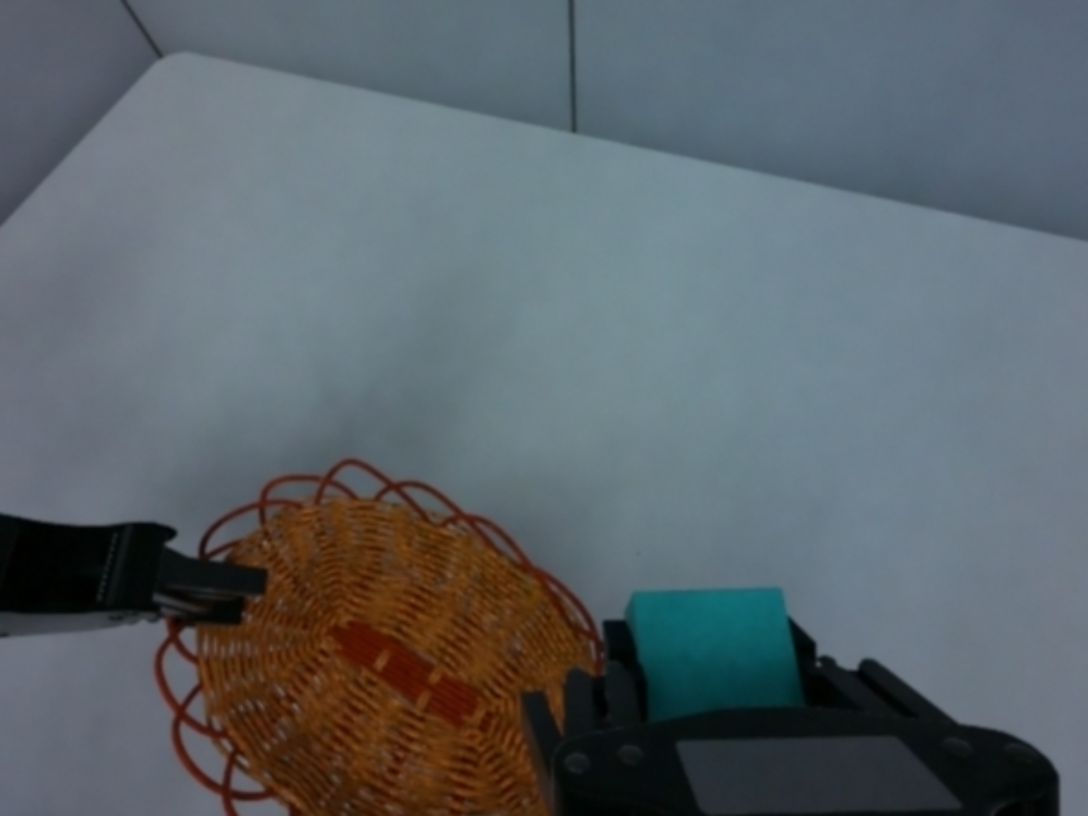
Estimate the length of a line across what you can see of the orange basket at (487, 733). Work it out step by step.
True size ~ 16.4 cm
Edge pixels: (165, 639), (599, 639)
Size in the image = 599 - 165 = 434 px
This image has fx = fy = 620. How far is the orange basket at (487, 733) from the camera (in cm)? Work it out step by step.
Distance = focal length * true size / size in the image = 620 * 16.4 / 434 = 23.4 cm
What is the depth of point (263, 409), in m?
0.401
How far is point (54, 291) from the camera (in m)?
0.464
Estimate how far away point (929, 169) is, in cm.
41.7
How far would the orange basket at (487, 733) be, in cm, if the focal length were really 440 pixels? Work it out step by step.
Distance = focal length * true size / size in the image = 440 * 16.4 / 434 = 16.6 cm
